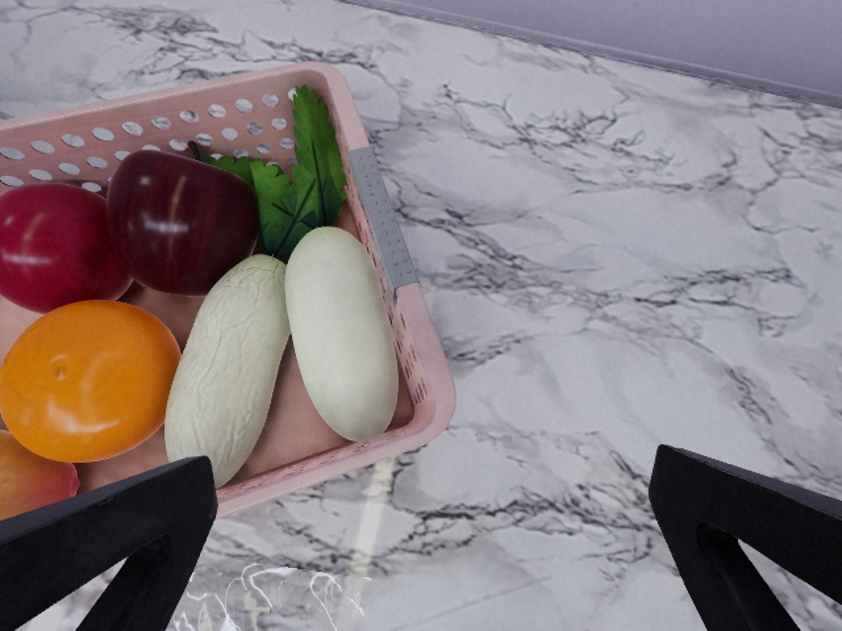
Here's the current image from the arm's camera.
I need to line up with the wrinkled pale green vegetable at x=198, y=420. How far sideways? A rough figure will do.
I'd say 4 inches to the left.
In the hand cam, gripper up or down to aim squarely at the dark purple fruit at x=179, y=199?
The gripper should go up.
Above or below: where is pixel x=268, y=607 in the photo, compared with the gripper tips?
In the photo, pixel x=268, y=607 is below the gripper tips.
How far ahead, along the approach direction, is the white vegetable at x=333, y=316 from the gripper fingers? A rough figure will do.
5 inches.
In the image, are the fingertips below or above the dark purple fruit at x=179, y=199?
In the image, the fingertips are below the dark purple fruit at x=179, y=199.
